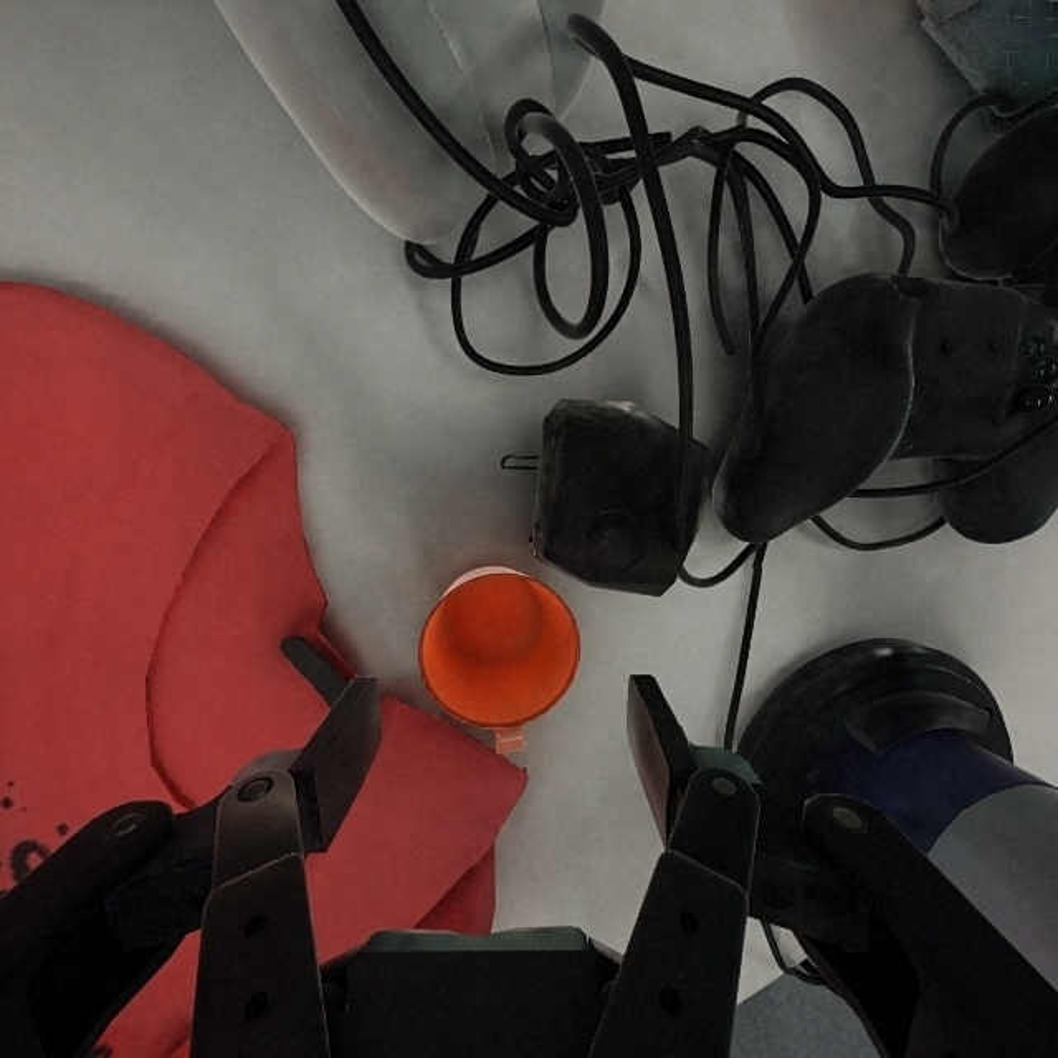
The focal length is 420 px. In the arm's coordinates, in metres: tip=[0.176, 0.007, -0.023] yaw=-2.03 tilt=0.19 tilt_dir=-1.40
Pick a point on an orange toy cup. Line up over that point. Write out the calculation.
Orange toy cup: pixel (491, 643)
Spot straight below the gripper: (494, 628)
Gap right in the picture: about -0.002 m
Gap up in the picture: about -0.008 m
Picture right, in the arm's axes = (cos(yaw), sin(yaw)) = (cos(-2.03), sin(-2.03)) = (-0.443, -0.896)
Picture up, in the arm's axes = (-sin(yaw), cos(yaw)) = (0.896, -0.443)
Move = gap right * picture right + gap up * picture up = -0.002 * (-0.443, -0.896) + (-0.008) * (0.896, -0.443) = (-0.006, 0.005) m
Target = tip + move = (0.176, 0.007) + (-0.006, 0.005) = (0.170, 0.012) m
Distance to move = sqrt((-0.006)^2 + 0.005^2) = 0.008 m
Lined up to begin with (within 0.02 m)? 0.008 < 0.02, so yes
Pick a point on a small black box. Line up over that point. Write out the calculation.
Small black box: pixel (604, 536)
Spot straight below the gripper: (494, 628)
Gap right in the picture: about 0.034 m
Gap up in the picture: about 0.047 m
Picture right, in the arm's axes = (cos(yaw), sin(yaw)) = (cos(-2.03), sin(-2.03)) = (-0.443, -0.896)
Picture up, in the arm's axes = (-sin(yaw), cos(yaw)) = (0.896, -0.443)
Move = gap right * picture right + gap up * picture up = 0.034 * (-0.443, -0.896) + 0.047 * (0.896, -0.443) = (0.027, -0.051) m
Target = tip + move = (0.176, 0.007) + (0.027, -0.051) = (0.203, -0.044) m
Distance to move = sqrt(0.027^2 + (-0.051)^2) = 0.058 m
Lined up to begin with (within 0.02 m)? 0.058 >= 0.02, so no
